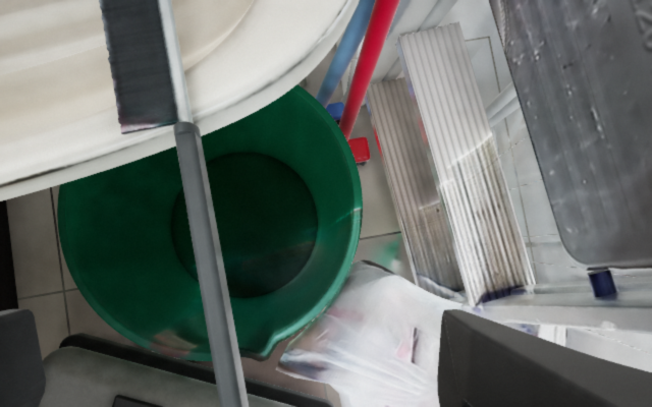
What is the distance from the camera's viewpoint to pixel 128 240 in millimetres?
901

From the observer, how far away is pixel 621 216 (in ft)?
1.299

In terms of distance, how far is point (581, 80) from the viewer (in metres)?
0.403

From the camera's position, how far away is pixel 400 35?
712mm

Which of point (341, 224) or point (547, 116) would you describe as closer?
point (547, 116)

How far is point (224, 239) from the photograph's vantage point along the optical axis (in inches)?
42.68

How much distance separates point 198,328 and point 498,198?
1.497ft

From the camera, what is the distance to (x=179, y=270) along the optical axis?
1048mm

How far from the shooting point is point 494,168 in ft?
2.207

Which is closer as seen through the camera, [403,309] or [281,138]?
[403,309]

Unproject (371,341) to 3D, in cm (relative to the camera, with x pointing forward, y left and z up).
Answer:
(70.4, -5.6, -16.9)

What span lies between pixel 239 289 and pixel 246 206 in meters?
0.157

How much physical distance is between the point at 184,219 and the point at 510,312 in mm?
690

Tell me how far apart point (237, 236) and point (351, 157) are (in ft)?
1.346

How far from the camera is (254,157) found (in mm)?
1101

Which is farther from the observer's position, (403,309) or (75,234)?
(75,234)

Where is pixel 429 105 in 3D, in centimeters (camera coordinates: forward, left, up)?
(69.2, -12.5, 11.8)
